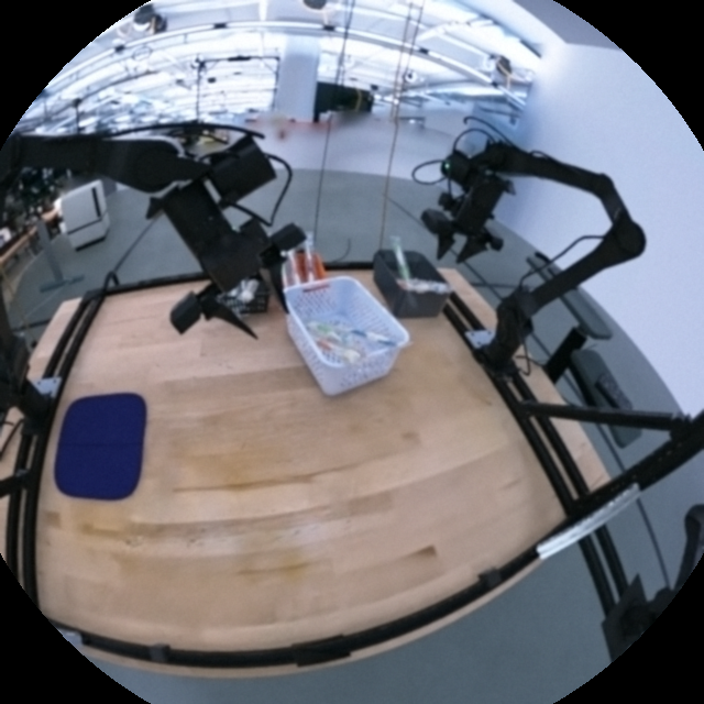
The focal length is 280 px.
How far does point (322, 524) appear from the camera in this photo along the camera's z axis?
30.1 centimetres

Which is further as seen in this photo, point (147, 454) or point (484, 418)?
point (484, 418)

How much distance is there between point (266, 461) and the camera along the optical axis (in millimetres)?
348

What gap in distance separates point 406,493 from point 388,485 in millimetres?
27

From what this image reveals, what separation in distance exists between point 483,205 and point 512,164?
98mm

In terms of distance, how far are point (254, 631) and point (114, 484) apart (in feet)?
0.89

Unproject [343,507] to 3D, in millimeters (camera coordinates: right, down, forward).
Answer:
(-11, 200, 321)

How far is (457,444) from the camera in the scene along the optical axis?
406 mm

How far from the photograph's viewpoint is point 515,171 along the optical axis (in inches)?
13.12

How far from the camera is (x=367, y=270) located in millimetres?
732

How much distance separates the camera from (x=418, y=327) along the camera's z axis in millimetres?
596

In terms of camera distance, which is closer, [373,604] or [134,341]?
[373,604]

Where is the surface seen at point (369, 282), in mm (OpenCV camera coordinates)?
(43, -177, 694)

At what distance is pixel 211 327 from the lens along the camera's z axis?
1.660ft

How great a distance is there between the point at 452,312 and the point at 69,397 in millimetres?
843

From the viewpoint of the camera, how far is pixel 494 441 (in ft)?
1.37

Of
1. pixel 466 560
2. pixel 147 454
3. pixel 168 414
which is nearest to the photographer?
pixel 466 560
